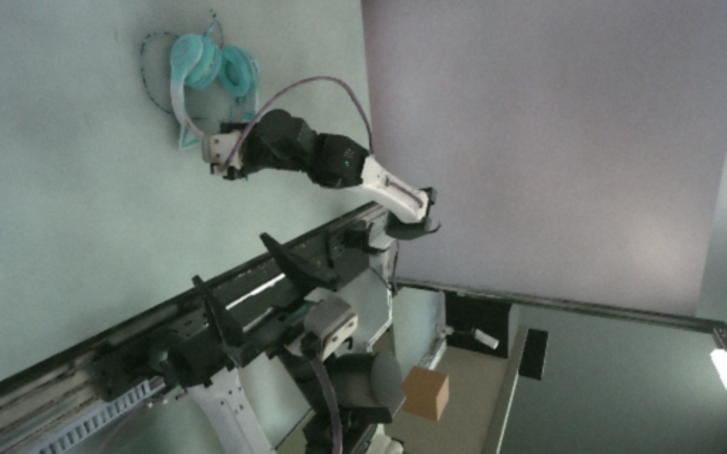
Question: In this photo, does pixel (192, 253) lie less than 40 cm from the point the shot was taken from? Yes or no?
Answer: no

Question: How far is pixel (347, 183) from me, looking through this camera? Answer in centimetres.
Answer: 61.8 cm

Question: Pick the nearer of pixel (100, 301) and pixel (189, 91).
Answer: pixel (100, 301)

Question: Please report the distance between the lens and pixel (111, 328). Answer in centimetres.
Answer: 60.5 cm

Question: Estimate depth: pixel (105, 273). Answer in centimetres.
Answer: 57.6 cm

Question: Could you estimate how far pixel (250, 63) is from the camera? Answer in centimetres.
Answer: 69.4 cm

Question: Find the real distance, not the image one, between pixel (192, 253) and pixel (347, 183). Answer in centimetres.
Answer: 33.3 cm

